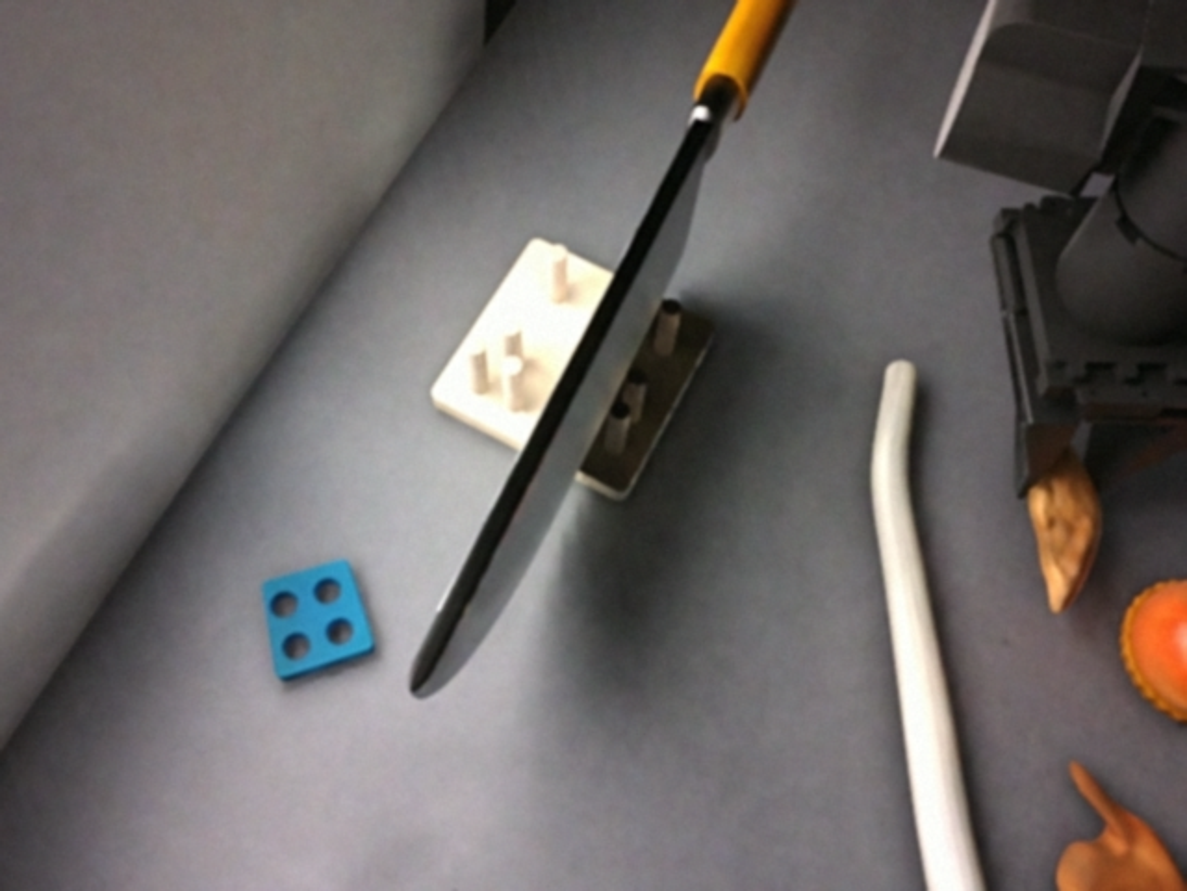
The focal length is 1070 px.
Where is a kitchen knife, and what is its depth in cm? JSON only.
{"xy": [664, 236], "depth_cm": 43.0}
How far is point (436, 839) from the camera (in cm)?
44.0
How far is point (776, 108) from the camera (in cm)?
62.4
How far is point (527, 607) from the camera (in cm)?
48.5
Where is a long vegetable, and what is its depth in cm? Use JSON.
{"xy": [946, 871], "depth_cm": 42.5}
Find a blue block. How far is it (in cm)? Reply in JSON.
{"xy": [301, 587], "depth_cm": 47.4}
